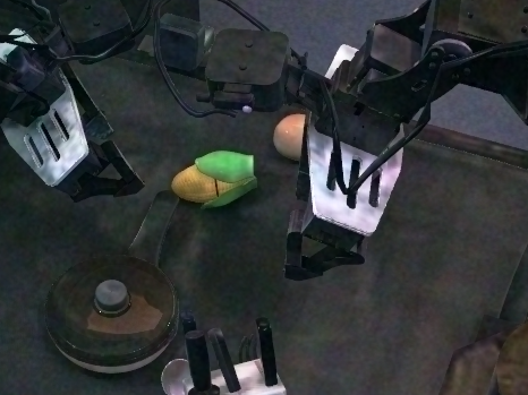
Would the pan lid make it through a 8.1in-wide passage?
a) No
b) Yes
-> b) Yes
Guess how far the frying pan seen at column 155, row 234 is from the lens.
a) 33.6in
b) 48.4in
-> b) 48.4in
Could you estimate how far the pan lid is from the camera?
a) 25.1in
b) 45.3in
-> b) 45.3in
